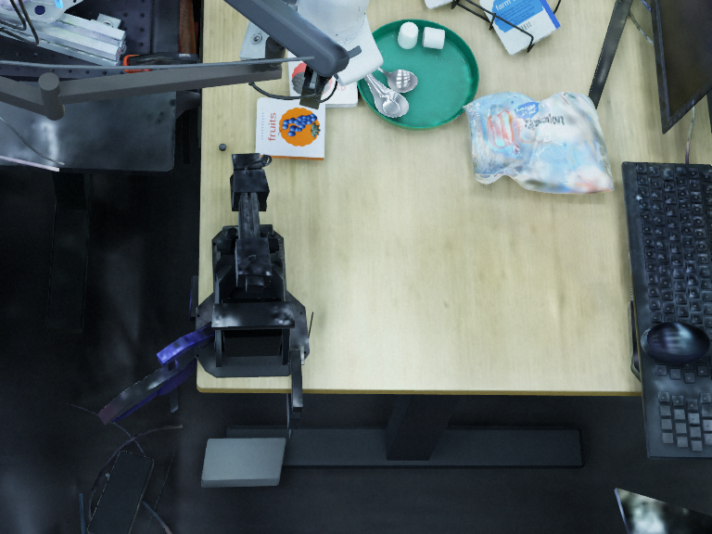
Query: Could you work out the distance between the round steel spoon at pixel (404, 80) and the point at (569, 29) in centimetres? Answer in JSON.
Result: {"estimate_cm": 28}
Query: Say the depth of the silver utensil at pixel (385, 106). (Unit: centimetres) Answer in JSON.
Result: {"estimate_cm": 224}
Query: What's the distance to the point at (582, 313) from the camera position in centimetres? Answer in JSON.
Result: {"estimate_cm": 214}
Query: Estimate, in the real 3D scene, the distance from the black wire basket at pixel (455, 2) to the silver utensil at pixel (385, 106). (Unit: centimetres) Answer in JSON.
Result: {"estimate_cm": 22}
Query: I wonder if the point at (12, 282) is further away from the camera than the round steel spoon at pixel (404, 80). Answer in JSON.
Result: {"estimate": true}
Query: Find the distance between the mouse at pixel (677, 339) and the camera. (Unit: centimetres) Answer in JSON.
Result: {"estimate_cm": 203}
